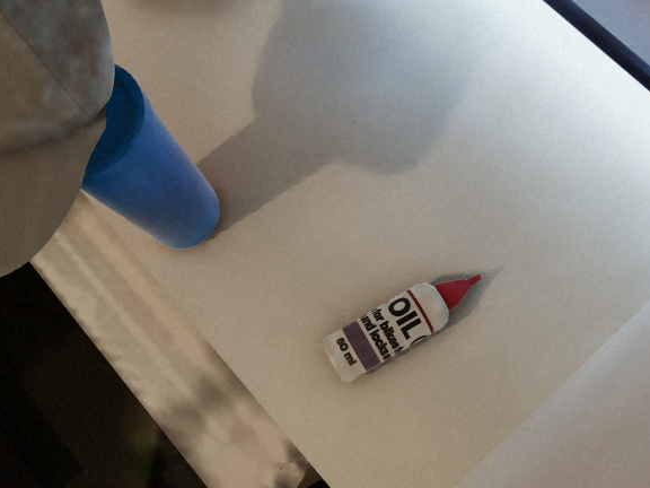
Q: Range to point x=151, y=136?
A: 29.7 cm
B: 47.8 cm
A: B
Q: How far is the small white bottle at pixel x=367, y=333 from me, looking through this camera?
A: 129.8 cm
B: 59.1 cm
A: B
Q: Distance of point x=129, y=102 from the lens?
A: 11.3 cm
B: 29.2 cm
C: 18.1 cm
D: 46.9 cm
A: D
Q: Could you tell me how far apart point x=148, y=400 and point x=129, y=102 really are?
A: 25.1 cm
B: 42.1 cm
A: B
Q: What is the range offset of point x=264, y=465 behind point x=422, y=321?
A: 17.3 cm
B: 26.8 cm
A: A
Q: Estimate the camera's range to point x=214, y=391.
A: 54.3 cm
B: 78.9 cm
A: B
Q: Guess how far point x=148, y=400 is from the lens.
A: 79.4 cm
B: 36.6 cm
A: A
